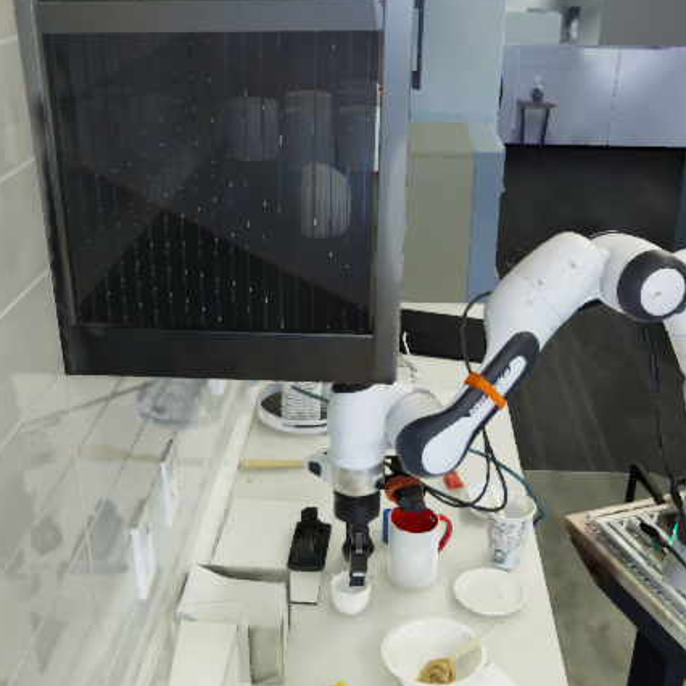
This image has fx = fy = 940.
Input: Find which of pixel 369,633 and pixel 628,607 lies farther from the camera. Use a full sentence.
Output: Comparing pixel 628,607 and pixel 369,633, the more distant object is pixel 628,607.
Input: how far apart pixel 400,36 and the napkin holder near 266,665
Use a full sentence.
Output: A string stretched from pixel 400,36 to the napkin holder near 266,665 would measure 0.93 m.
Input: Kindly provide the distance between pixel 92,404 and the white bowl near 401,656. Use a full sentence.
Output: The direct distance between pixel 92,404 and the white bowl near 401,656 works out to 0.66 m.
